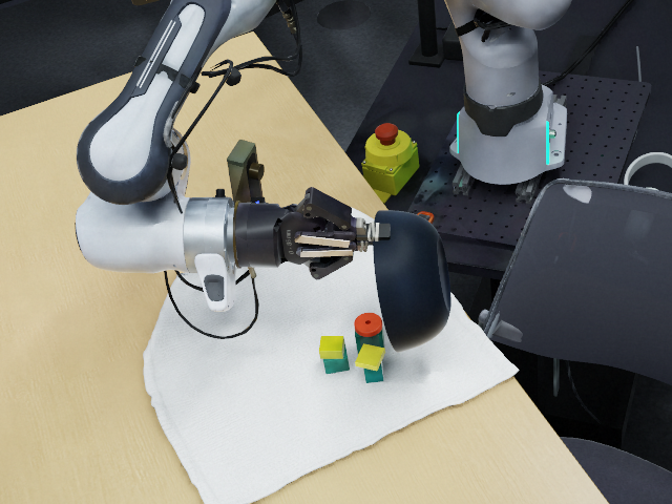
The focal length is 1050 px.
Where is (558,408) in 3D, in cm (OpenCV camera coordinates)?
(47.6, 33.7, 226.5)

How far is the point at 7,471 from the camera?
1.306m

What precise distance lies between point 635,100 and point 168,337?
938 millimetres

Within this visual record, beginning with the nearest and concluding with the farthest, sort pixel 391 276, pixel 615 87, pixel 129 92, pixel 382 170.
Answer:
pixel 129 92
pixel 391 276
pixel 382 170
pixel 615 87

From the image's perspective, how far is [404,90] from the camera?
198.2 cm

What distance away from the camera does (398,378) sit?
1.335 metres

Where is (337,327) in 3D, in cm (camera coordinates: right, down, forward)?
(0.2, 10.1, 141.4)

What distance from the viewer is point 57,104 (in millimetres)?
1912

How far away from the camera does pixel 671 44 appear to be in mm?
1963

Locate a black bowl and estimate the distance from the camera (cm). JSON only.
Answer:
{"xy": [411, 298], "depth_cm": 117.9}

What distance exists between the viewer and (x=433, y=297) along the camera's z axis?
1.191 m

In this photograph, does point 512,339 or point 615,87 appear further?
point 615,87

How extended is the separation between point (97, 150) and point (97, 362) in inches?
16.85

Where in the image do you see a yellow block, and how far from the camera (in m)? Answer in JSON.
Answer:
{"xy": [366, 352], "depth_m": 1.315}

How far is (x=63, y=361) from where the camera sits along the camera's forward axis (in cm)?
143.4

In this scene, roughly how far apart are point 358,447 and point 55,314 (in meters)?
0.517

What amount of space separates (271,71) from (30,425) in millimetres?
823

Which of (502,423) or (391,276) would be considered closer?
(391,276)

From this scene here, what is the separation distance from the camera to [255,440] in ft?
4.236
